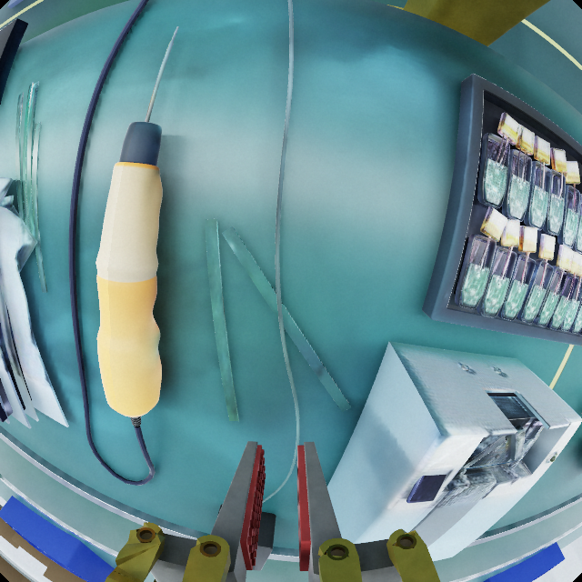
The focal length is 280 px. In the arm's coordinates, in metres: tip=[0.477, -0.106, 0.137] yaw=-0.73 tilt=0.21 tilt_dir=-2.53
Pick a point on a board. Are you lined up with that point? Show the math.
Board: at (516, 290)
Going straight down, the gripper lands at: (289, 375)
Error right in the image ≈ 0.153 m
Error up in the image ≈ 0.069 m
Image right, in the arm's axes = (cos(yaw), sin(yaw)) = (cos(-0.73), sin(-0.73)) = (0.745, -0.667)
Image up, in the arm's axes = (-sin(yaw), cos(yaw)) = (0.667, 0.745)
Move = error right × image right + error up × image up = 0.153 × (0.745, -0.667) + 0.069 × (0.667, 0.745) = (0.160, -0.051) m
New position = tip + move = (0.477, -0.106) + (0.160, -0.051) = (0.637, -0.157) m
Distance to move = √(0.160² + (-0.051)²) = 0.168 m
Lined up (within 0.02 m)? 0.168 ≥ 0.02, so no
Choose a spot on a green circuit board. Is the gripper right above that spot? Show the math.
Green circuit board: at (536, 214)
Going straight down, the gripper lands at: (289, 375)
Error right in the image ≈ 0.165 m
Error up in the image ≈ 0.122 m
Image right, in the arm's axes = (cos(yaw), sin(yaw)) = (cos(-0.73), sin(-0.73)) = (0.745, -0.667)
Image up, in the arm's axes = (-sin(yaw), cos(yaw)) = (0.667, 0.745)
Move = error right × image right + error up × image up = 0.165 × (0.745, -0.667) + 0.122 × (0.667, 0.745) = (0.204, -0.019) m
New position = tip + move = (0.477, -0.106) + (0.204, -0.019) = (0.681, -0.125) m
Distance to move = √(0.204² + (-0.019)²) = 0.205 m
Lined up (within 0.02 m)? 0.205 ≥ 0.02, so no
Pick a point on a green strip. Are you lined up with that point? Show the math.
Green strip: at (221, 333)
Going straight down, the gripper lands at: (289, 375)
Error right in the image ≈ -0.045 m
Error up in the image ≈ 0.031 m
Image right, in the arm's axes = (cos(yaw), sin(yaw)) = (cos(-0.73), sin(-0.73)) = (0.745, -0.667)
Image up, in the arm's axes = (-sin(yaw), cos(yaw)) = (0.667, 0.745)
Move = error right × image right + error up × image up = -0.045 × (0.745, -0.667) + 0.031 × (0.667, 0.745) = (-0.013, 0.053) m
New position = tip + move = (0.477, -0.106) + (-0.013, 0.053) = (0.464, -0.053) m
Distance to move = √((-0.013)² + 0.053²) = 0.055 m
Lined up (within 0.02 m)? 0.055 ≥ 0.02, so no
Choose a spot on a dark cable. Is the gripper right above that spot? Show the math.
Dark cable: at (93, 106)
Going straight down, the gripper lands at: (289, 375)
Error right in the image ≈ -0.143 m
Error up in the image ≈ 0.199 m
Image right, in the arm's axes = (cos(yaw), sin(yaw)) = (cos(-0.73), sin(-0.73)) = (0.745, -0.667)
Image up, in the arm's axes = (-sin(yaw), cos(yaw)) = (0.667, 0.745)
Move = error right × image right + error up × image up = -0.143 × (0.745, -0.667) + 0.199 × (0.667, 0.745) = (0.026, 0.244) m
New position = tip + move = (0.477, -0.106) + (0.026, 0.244) = (0.503, 0.138) m
Distance to move = √(0.026² + 0.244²) = 0.245 m
Lined up (within 0.02 m)? 0.245 ≥ 0.02, so no
